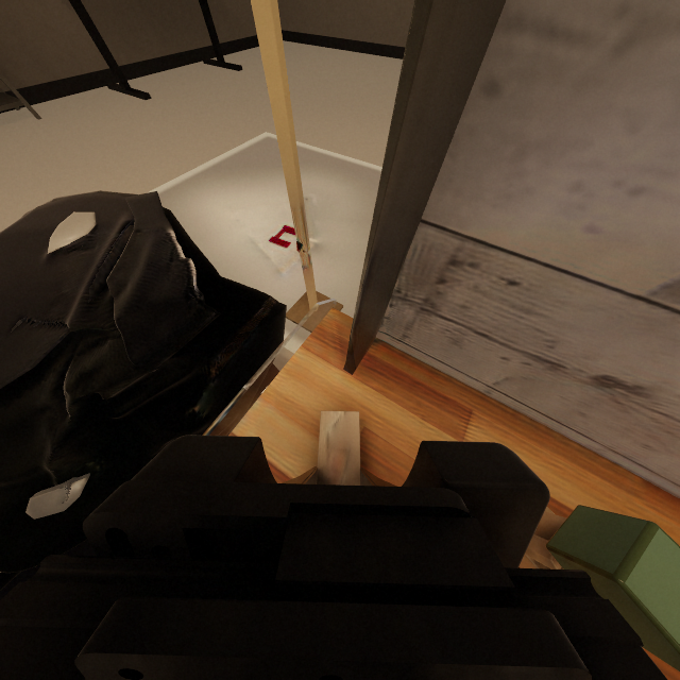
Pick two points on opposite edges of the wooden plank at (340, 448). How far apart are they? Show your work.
Physical size ≈ 2.8 cm
Opposite edges: (318, 448), (360, 448)
Apparent size = 360 - 318 = 42 px
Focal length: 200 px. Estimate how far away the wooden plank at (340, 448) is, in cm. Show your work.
Distance = focal length × physical size / apparent size = 200 × 2.8 / 42 = 13.3 cm
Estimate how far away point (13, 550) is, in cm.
16.3
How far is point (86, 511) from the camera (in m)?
0.22
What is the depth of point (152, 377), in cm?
22.9
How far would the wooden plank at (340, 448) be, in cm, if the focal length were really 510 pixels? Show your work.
Distance = focal length × physical size / apparent size = 510 × 2.8 / 42 = 34.0 cm
